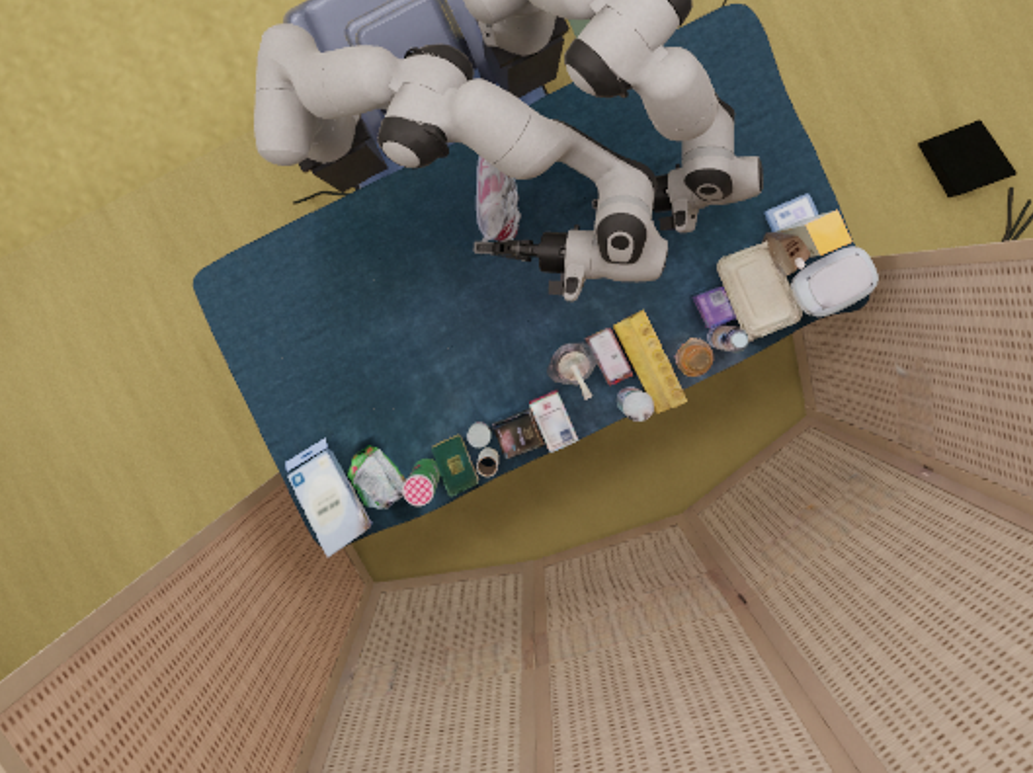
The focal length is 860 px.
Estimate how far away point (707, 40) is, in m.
1.905
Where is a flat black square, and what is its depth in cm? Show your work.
Position in the image: (957, 172)
Edges: (956, 129), (978, 187)
Apparent span = √((978 - 956)² + (187 - 129)²) = 62 px
Actual span ≈ 18.4 cm
Depth = focal length × actual span / apparent span = 860 × 18.4 / 62 = 255.2 cm
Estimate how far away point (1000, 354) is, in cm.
152.3
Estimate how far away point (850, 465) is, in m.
2.173
